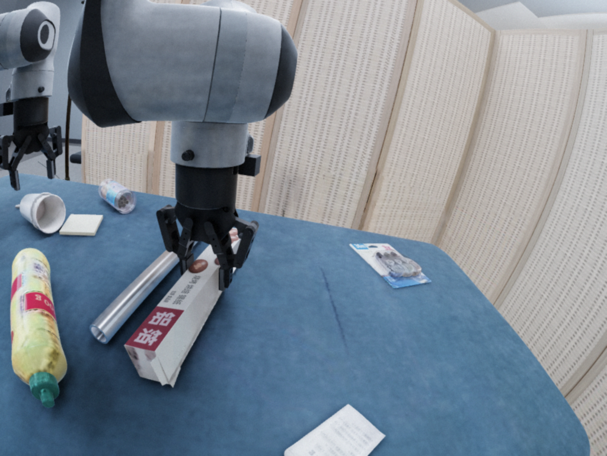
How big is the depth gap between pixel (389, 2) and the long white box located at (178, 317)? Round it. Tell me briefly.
Just about 23in.
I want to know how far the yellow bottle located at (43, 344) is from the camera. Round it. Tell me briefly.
6in or so.
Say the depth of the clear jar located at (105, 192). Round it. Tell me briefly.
20in, roughly.
